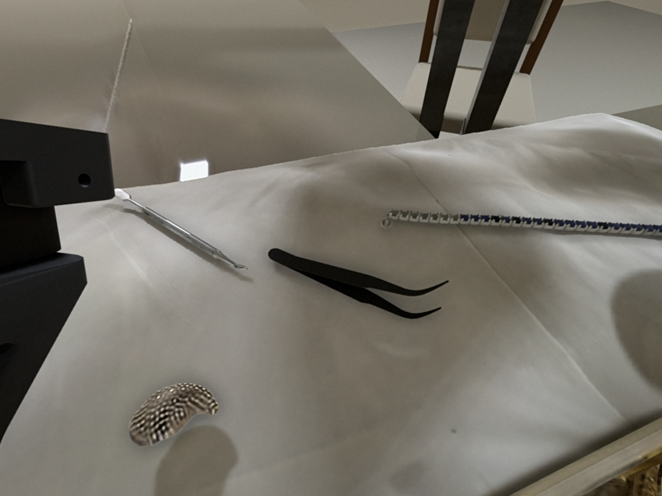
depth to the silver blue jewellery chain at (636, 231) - 18.0cm
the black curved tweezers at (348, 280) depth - 15.3cm
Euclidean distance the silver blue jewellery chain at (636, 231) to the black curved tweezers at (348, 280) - 17.9cm
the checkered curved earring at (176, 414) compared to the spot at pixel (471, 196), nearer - the checkered curved earring at (176, 414)
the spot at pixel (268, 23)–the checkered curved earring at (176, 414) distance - 70.4cm
